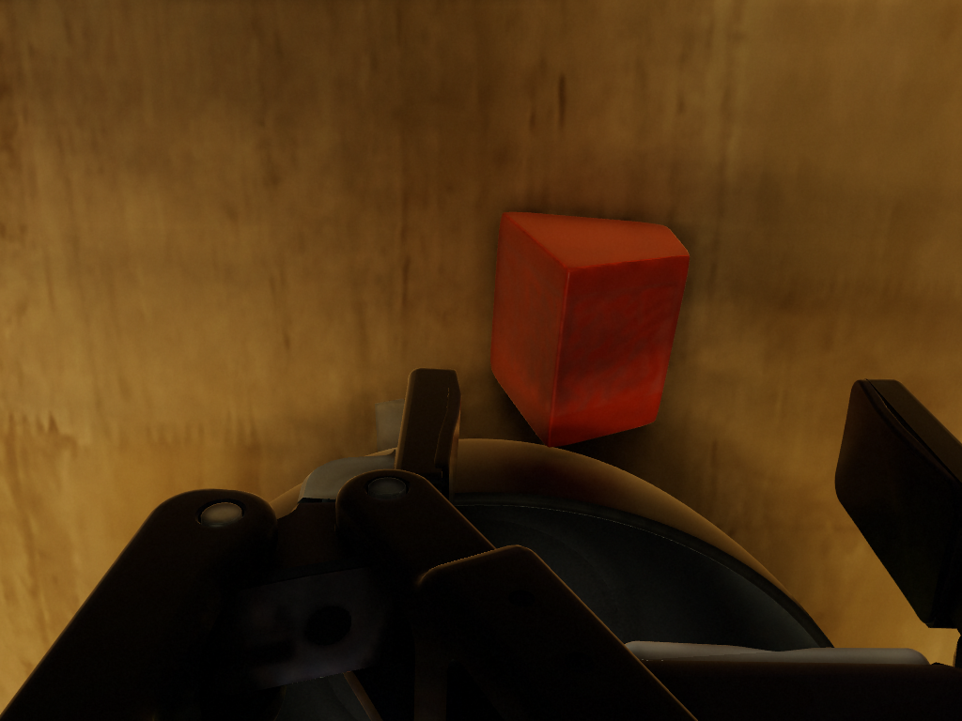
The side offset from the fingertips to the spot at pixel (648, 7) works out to 8 mm to the right.
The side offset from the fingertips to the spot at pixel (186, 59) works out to 89 mm to the left.
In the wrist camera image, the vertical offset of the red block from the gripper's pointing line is 3 mm up.
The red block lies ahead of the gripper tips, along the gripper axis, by 38 mm.
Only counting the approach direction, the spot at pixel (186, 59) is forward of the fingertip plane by 67 mm.
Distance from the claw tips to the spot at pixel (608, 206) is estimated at 71 mm.
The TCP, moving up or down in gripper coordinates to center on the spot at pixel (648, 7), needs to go 61 mm up.
